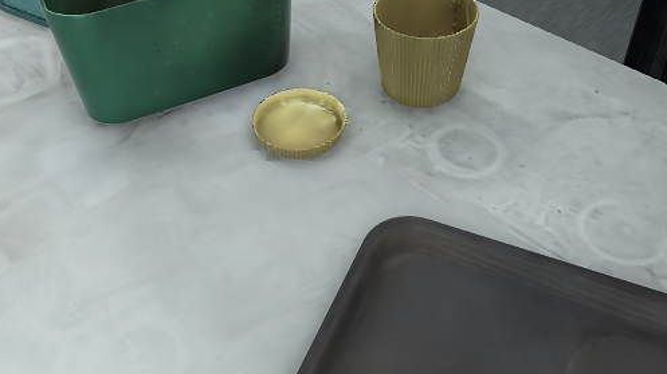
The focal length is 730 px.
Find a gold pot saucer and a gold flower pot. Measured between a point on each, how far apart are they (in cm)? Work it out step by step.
Gold pot saucer: at (302, 115), depth: about 73.2 cm
Gold flower pot: at (436, 16), depth: about 74.2 cm
Offset across the image: about 16.9 cm
Depth offset = 74.2 - 73.2 = 1.0 cm
Distance = sqrt(offset across the image^2 + depth offset^2) = sqrt(16.9^2 + 1.0^2) = 16.9 cm
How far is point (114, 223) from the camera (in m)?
0.654
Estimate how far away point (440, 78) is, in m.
0.694
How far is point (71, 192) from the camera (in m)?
0.689
